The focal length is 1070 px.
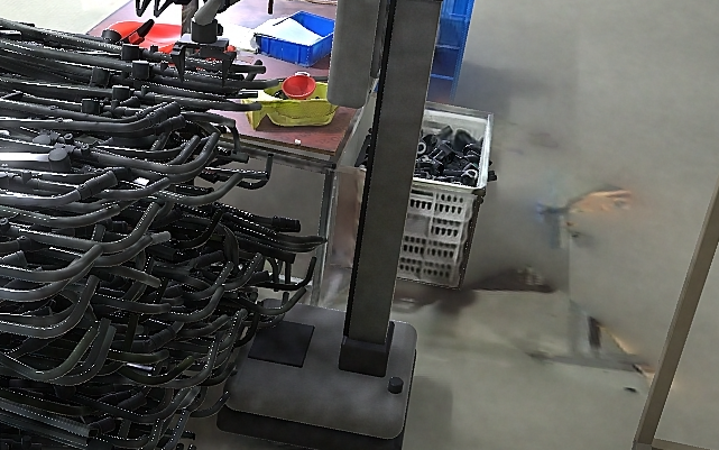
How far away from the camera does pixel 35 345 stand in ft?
6.334

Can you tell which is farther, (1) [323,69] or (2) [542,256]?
(2) [542,256]

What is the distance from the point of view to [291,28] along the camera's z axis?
12.180 ft

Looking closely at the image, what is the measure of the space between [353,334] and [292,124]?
2.343 feet

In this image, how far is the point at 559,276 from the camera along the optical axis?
150.28 inches

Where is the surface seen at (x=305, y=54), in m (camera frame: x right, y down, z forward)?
(-0.181, -0.570, 3.574)

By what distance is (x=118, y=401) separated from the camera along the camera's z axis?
7.193ft

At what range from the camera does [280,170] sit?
430.7cm

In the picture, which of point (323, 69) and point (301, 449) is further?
point (323, 69)

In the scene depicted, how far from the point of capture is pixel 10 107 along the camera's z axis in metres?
2.302

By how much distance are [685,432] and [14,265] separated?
2083mm

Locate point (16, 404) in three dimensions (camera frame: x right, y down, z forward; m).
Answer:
(-0.637, 0.333, 1.955)

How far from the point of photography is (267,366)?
2.797 m

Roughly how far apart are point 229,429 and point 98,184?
1017mm

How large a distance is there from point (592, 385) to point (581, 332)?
0.954 ft

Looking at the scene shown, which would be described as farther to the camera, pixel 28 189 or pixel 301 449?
pixel 301 449

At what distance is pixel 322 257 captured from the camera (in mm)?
3221

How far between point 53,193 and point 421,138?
2143 mm

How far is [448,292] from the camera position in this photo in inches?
142.71

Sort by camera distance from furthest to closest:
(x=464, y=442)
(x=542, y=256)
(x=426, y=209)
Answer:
1. (x=542, y=256)
2. (x=426, y=209)
3. (x=464, y=442)

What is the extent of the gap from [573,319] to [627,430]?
57.5 cm

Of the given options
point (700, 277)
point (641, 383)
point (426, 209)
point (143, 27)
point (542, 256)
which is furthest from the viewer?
point (542, 256)

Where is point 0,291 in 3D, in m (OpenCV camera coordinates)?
(-0.587, 0.108, 1.725)
